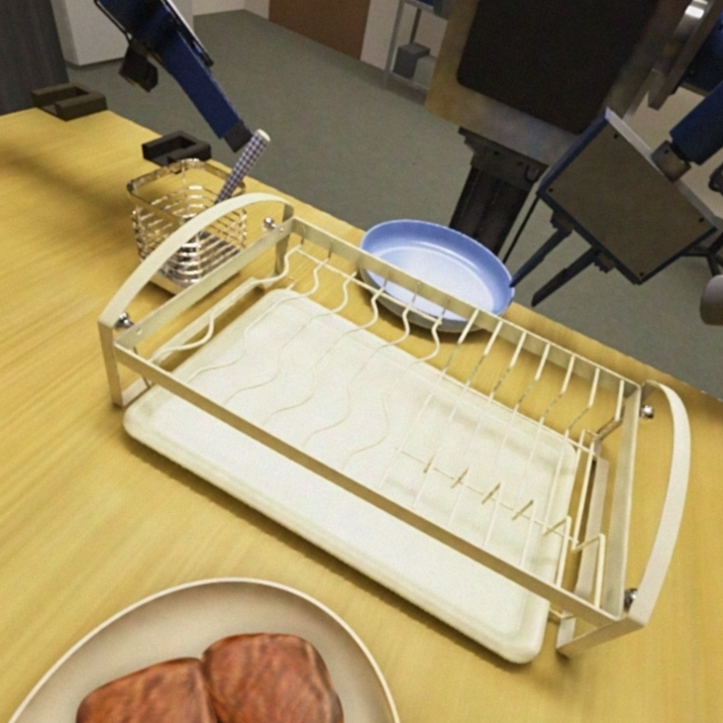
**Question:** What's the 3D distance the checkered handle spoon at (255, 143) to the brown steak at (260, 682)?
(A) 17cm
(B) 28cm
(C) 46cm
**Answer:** C

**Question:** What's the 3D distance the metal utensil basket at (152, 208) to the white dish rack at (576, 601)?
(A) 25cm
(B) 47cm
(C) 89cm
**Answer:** B

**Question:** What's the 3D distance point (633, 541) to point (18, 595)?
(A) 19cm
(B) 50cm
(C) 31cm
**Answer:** B

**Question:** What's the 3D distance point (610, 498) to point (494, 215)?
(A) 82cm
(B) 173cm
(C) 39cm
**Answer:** A

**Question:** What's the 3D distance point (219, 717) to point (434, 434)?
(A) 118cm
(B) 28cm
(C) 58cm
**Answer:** B

